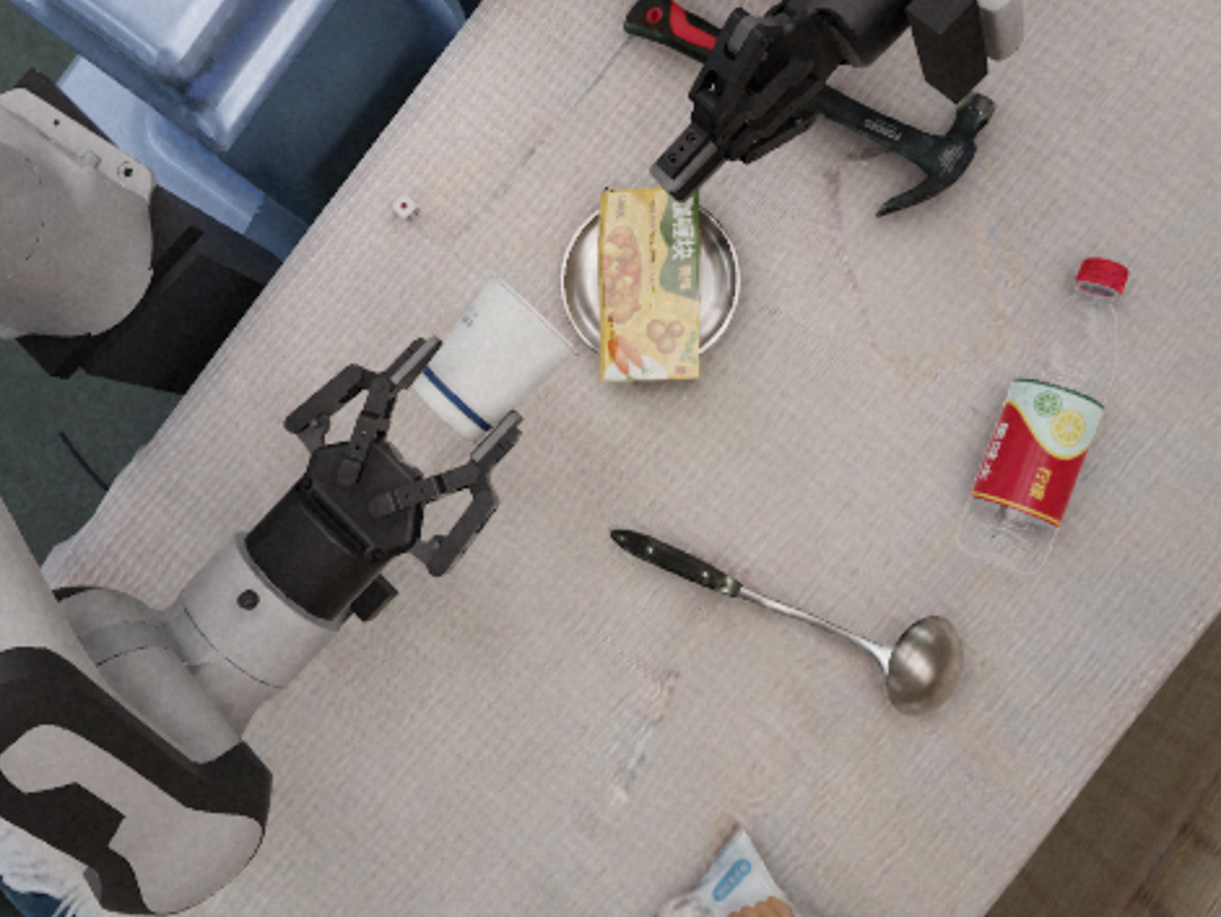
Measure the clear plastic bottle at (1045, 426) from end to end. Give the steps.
Real span ~ 21.2 cm
Edges: (994, 563), (1099, 283)
Span in pixels = sqrt((1099 - 994)**2 + (563 - 283)**2) = 299 px
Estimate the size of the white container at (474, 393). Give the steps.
Real span ~ 8.3 cm
Edges: (436, 412), (537, 312)
Span in pixels = sqrt((537 - 436)**2 + (412 - 312)**2) = 142 px
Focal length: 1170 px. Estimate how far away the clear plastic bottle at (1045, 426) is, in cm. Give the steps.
Distance from the camera = focal length * real span / span in pixels = 1170 * 21.2 / 299 = 83.0 cm
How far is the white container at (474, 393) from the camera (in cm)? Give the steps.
Distance from the camera = focal length * real span / span in pixels = 1170 * 8.3 / 142 = 68.4 cm
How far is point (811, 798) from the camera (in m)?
0.864
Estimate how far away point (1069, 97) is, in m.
0.881
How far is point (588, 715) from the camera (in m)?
0.895
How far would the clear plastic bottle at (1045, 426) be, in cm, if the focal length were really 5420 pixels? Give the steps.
Distance from the camera = focal length * real span / span in pixels = 5420 * 21.2 / 299 = 384.3 cm
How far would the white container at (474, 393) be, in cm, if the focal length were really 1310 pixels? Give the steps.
Distance from the camera = focal length * real span / span in pixels = 1310 * 8.3 / 142 = 76.6 cm
